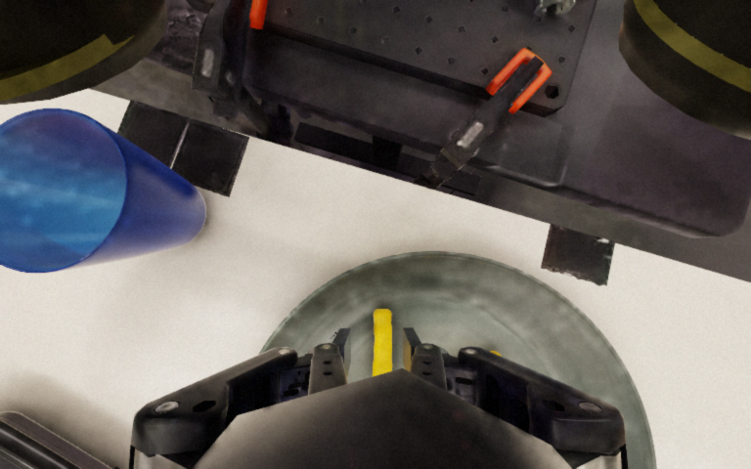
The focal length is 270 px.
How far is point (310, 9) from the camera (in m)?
0.199
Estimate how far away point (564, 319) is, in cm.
17.0
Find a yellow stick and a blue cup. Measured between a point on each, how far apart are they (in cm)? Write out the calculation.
Yellow stick: pixel (382, 335), depth ≈ 17.6 cm
Blue cup: pixel (52, 166), depth ≈ 15.0 cm
Gap across the image ≈ 21.4 cm
Depth gap = 17.6 - 15.0 = 2.6 cm
Total distance = √(gap across the image² + depth gap²) = √(21.4² + 2.6²) = 21.6 cm
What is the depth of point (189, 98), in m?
0.984
